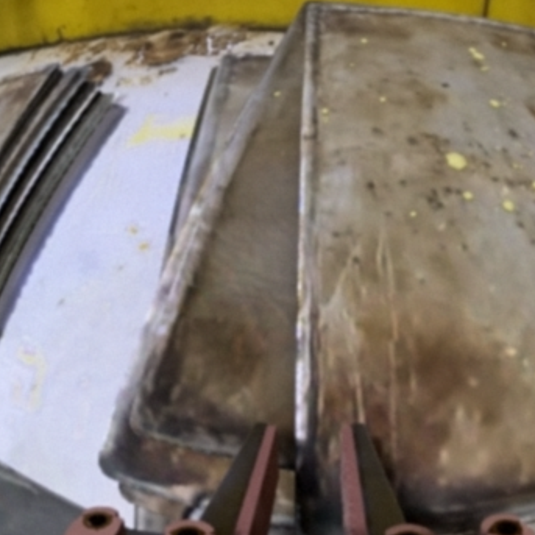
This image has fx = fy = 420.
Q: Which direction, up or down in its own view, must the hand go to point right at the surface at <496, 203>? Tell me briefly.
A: Go up to aim at the surface at <496, 203>.
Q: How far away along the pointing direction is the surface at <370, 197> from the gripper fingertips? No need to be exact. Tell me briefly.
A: I'd say 10 cm.
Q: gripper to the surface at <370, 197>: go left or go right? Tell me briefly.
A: Right.
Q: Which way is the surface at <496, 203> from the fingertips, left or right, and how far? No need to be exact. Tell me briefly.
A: Roughly 10 cm right.
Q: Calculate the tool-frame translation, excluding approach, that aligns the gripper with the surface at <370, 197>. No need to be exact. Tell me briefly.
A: You'd move 3 cm right and 9 cm up.
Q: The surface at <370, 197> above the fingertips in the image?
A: Yes.
